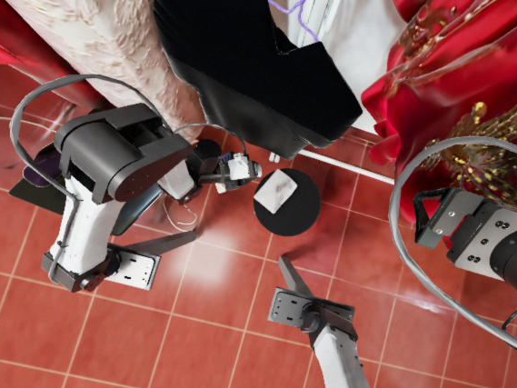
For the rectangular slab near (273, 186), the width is 9.3 cm.
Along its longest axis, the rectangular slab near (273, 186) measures 13.8 cm.
